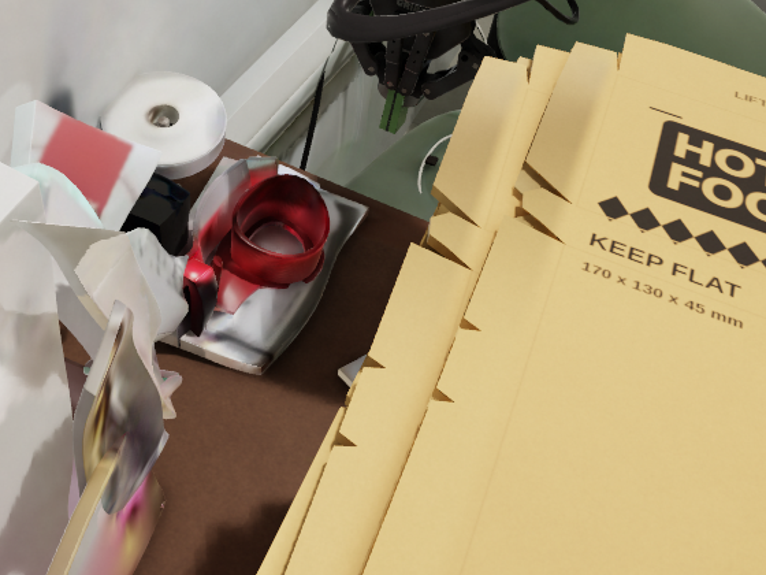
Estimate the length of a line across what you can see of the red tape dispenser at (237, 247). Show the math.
True size ~ 9.6 cm
Opposite edges: (208, 187), (258, 288)
Size in the image = sqrt((258 - 208)**2 + (288 - 187)**2) = 113 px
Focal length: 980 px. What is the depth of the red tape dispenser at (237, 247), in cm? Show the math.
Depth = focal length * true size / size in the image = 980 * 9.6 / 113 = 83.3 cm
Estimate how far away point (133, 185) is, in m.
0.69
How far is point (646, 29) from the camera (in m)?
1.36
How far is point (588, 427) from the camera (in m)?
0.34
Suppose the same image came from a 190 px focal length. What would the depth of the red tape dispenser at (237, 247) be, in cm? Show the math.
Depth = focal length * true size / size in the image = 190 * 9.6 / 113 = 16.1 cm
